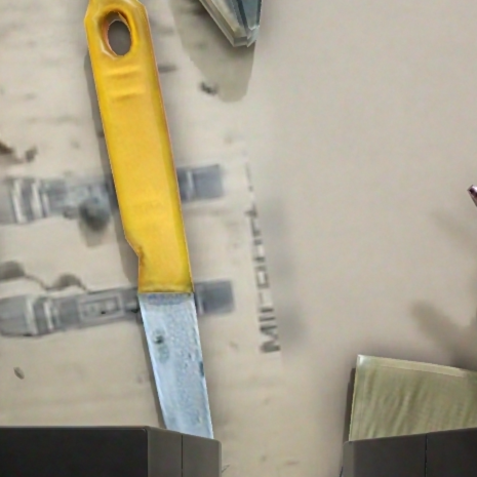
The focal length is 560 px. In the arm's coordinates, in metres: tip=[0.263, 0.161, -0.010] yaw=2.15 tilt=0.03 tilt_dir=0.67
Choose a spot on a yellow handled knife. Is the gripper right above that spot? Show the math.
Yellow handled knife: at (118, 102)
Spot straight below the gripper: (267, 379)
Gap right in the picture ≈ -0.055 m
Gap up in the picture ≈ 0.106 m
Picture right, in the arm's axes = (cos(yaw), sin(yaw)) = (cos(2.15), sin(2.15)) = (-0.547, 0.837)
Picture up, in the arm's axes = (-sin(yaw), cos(yaw)) = (-0.837, -0.547)
Move = gap right × picture right + gap up × picture up = -0.055 × (-0.547, 0.837) + 0.106 × (-0.837, -0.547) = (-0.059, -0.104) m
Goal = tip + move = (0.263, 0.161) + (-0.059, -0.104) = (0.204, 0.057) m
Length of the move = √((-0.059)² + (-0.104)²) = 0.120 m
Lined up (within 0.02 m)? 0.120 ≥ 0.02, so no
